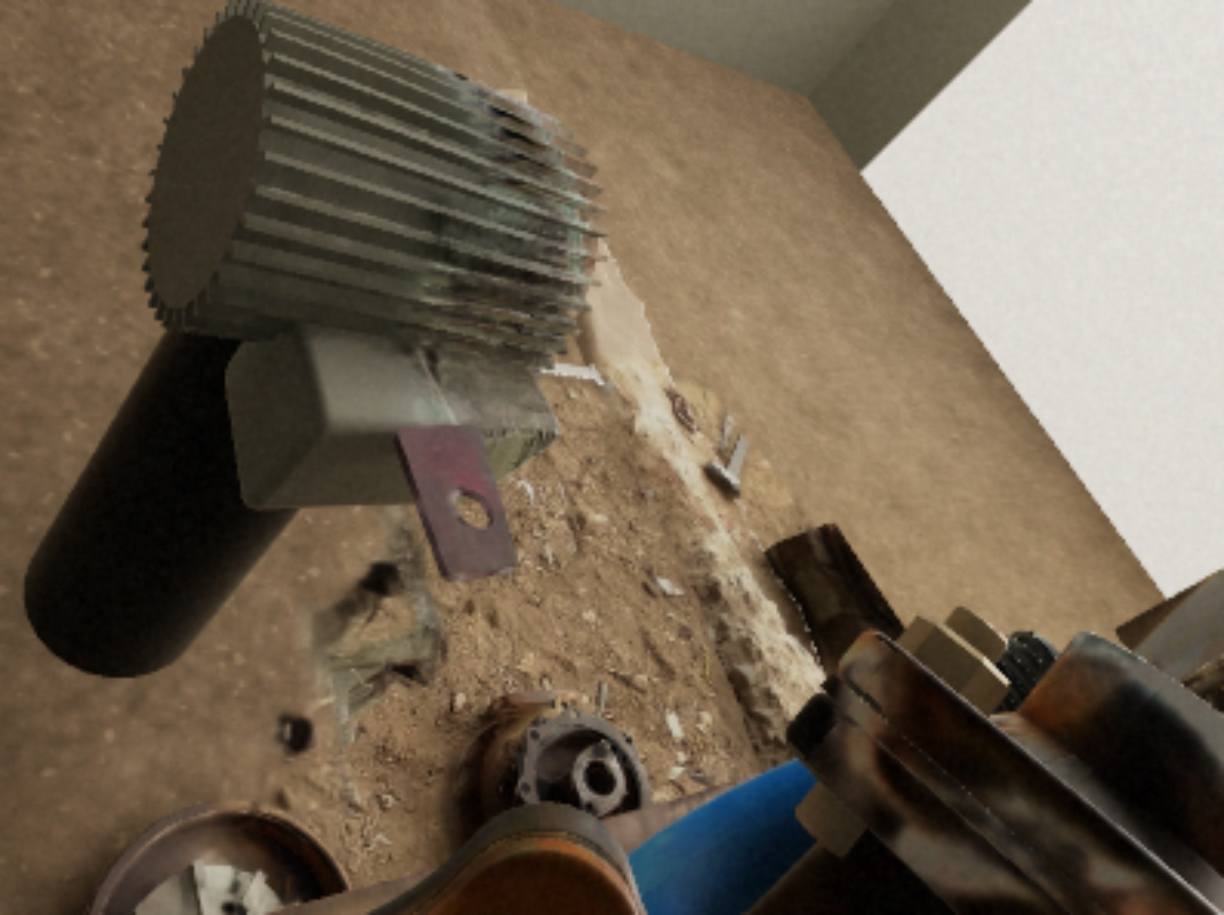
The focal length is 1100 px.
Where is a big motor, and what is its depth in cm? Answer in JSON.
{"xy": [294, 183], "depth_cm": 73.1}
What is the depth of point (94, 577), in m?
1.068
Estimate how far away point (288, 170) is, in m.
0.729
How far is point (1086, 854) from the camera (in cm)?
12.6
